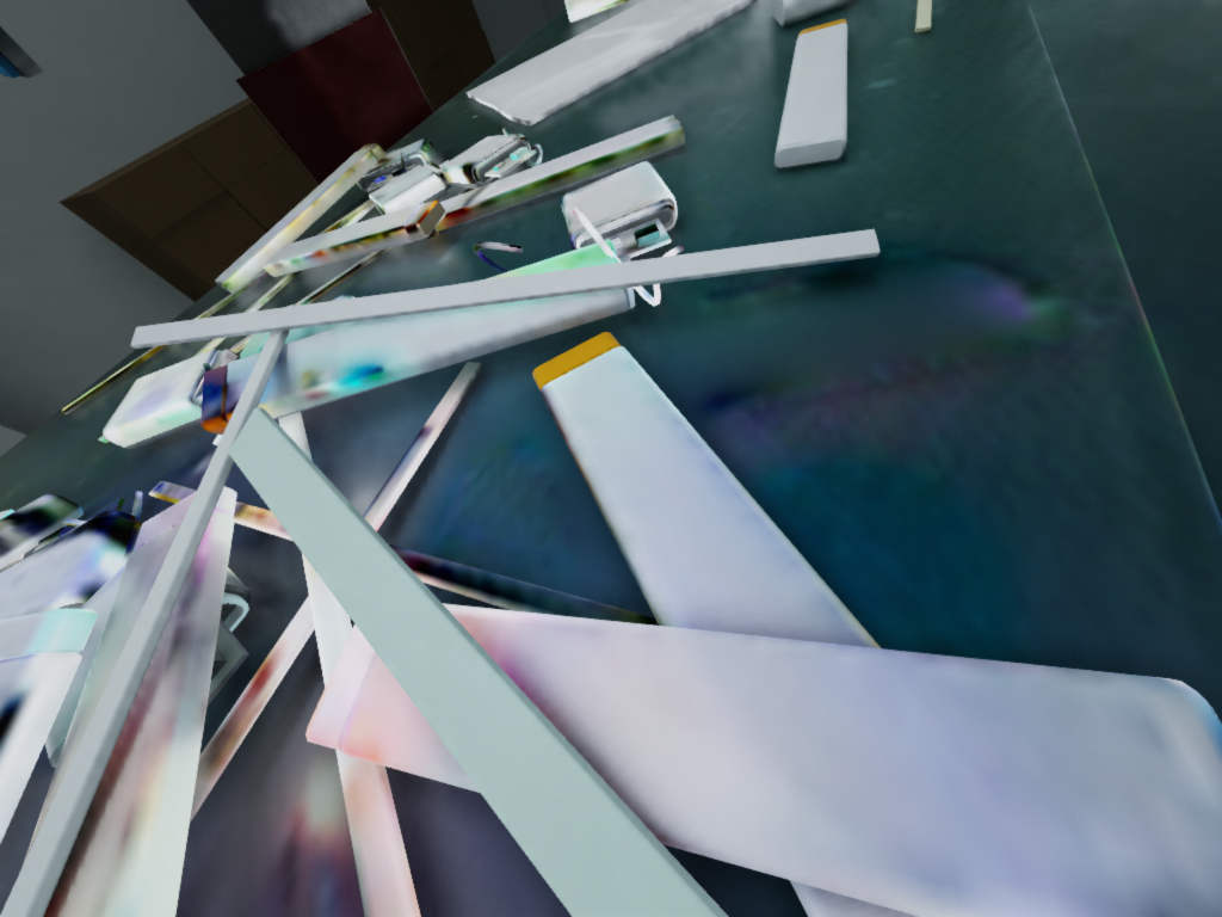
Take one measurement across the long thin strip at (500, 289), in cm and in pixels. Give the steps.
Physical size ≈ 23.7 cm
Edge pixels: (133, 335), (878, 242)
Size in pixels = √((878 − 133)² + (335 − 242)²) = 751 px
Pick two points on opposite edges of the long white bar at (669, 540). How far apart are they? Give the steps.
Physical size ≈ 2.7 cm
Edge pixels: (632, 572), (738, 482)
Size in pixels = √((738 − 632)² + (572 − 482)²) = 139 px
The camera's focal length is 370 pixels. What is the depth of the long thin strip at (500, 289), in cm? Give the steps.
Depth = focal length × physical size / size in pixels = 370 × 23.7 / 751 = 11.7 cm
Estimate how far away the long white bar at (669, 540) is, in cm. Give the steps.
Depth = focal length × physical size / size in pixels = 370 × 2.7 / 139 = 7.2 cm
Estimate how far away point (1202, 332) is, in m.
0.077
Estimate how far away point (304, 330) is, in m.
0.135
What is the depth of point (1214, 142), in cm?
10.2
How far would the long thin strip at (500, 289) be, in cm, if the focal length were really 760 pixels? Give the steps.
Depth = focal length × physical size / size in pixels = 760 × 23.7 / 751 = 24.0 cm
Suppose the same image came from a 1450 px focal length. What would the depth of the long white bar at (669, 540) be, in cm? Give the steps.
Depth = focal length × physical size / size in pixels = 1450 × 2.7 / 139 = 28.2 cm
